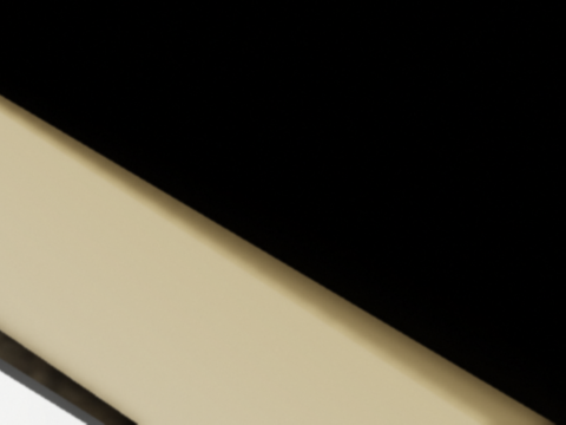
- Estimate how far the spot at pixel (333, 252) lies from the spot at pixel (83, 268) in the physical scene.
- ~116 millimetres
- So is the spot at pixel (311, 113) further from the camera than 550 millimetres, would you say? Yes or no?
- No
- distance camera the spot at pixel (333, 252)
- ~386 millimetres
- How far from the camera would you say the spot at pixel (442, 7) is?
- ~288 millimetres
